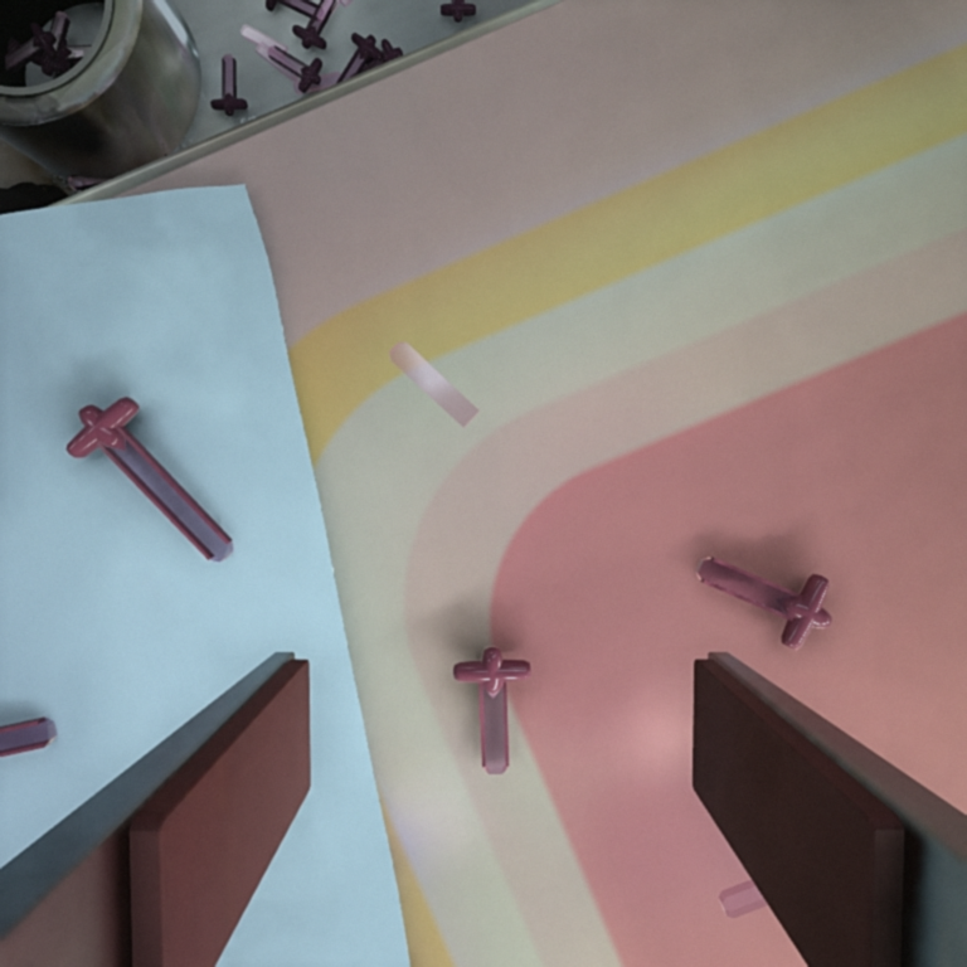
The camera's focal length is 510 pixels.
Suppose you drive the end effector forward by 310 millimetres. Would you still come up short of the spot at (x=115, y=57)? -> Nope.
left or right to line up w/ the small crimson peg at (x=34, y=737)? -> Left.
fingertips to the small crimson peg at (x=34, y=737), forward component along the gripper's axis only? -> 1.1 inches.
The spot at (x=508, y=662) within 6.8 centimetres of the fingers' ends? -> Yep.
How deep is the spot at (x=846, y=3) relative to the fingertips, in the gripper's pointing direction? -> 1.3 inches.
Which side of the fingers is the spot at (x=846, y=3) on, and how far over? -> Right: 3.2 inches.
